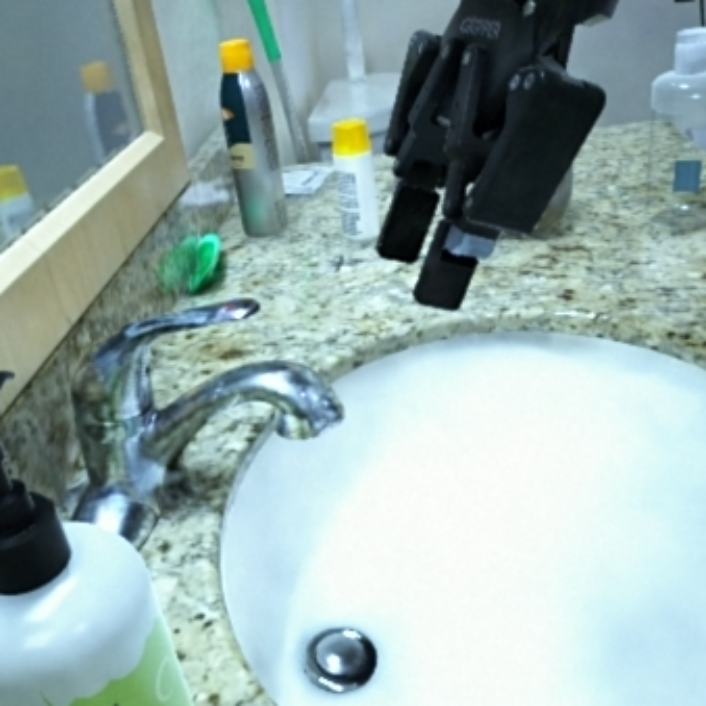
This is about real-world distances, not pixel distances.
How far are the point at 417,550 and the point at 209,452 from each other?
0.199 metres

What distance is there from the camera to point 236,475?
1.619 ft

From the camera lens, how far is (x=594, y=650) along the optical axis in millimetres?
503

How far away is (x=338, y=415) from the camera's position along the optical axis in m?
0.434

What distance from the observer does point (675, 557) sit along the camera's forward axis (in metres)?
0.535

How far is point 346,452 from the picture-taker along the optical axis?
25.33 inches

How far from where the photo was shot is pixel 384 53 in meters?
2.114

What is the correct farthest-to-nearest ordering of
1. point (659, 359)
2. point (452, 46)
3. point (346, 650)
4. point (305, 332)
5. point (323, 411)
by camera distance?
point (305, 332), point (659, 359), point (346, 650), point (323, 411), point (452, 46)

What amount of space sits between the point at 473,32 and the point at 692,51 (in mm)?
423

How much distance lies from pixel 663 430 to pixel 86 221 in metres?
0.444

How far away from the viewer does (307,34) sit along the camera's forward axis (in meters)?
1.927

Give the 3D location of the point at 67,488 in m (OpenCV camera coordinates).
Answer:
(-0.183, 0.087, 0.492)

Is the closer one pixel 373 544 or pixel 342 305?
pixel 373 544

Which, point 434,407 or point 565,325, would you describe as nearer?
point 565,325

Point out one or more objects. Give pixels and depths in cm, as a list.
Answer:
- faucet [115, 402]: 42.3 cm
- white bottle [350, 182]: 78.6 cm
- metal tap [148, 492]: 44.8 cm
- clear bottle [684, 194]: 71.9 cm

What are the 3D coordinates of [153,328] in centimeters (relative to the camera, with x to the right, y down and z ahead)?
(-10.7, -1.3, 41.6)

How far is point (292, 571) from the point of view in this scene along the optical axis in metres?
0.587

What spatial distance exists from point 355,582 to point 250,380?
0.245m
